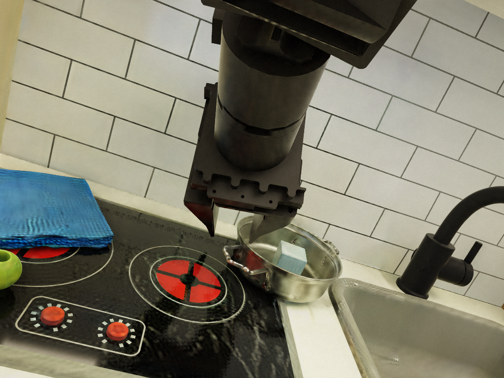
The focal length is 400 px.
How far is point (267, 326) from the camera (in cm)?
29.1
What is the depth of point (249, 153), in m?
0.259
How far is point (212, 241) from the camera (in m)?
0.376
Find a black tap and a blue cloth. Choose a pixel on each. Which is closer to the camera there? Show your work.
Black tap: pixel (464, 280), depth ≈ 43.1 cm
Blue cloth: pixel (64, 210), depth ≈ 31.6 cm
Depths: 31.6 < 43.1
Closer: blue cloth
